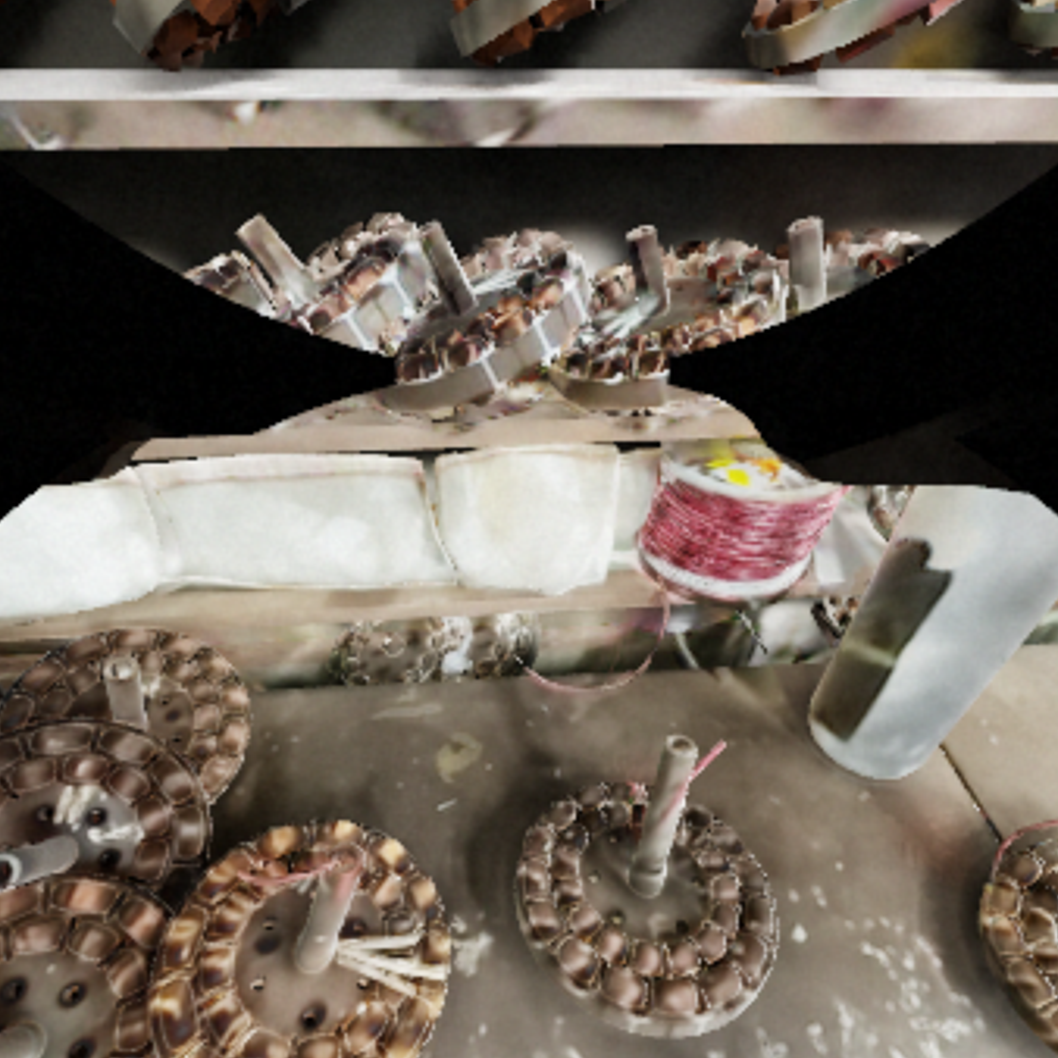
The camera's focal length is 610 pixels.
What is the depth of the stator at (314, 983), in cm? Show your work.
Real span ≈ 13.3 cm
Edges: (178, 905), (422, 1046)
Span in pixels = √((422 − 178)² + (1046 − 905)²) = 282 px
Distance from the camera = focal length × real span / span in pixels = 610 × 13.3 / 282 = 28.8 cm
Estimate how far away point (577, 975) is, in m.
0.280
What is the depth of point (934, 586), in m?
0.301
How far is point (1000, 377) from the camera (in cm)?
1.7
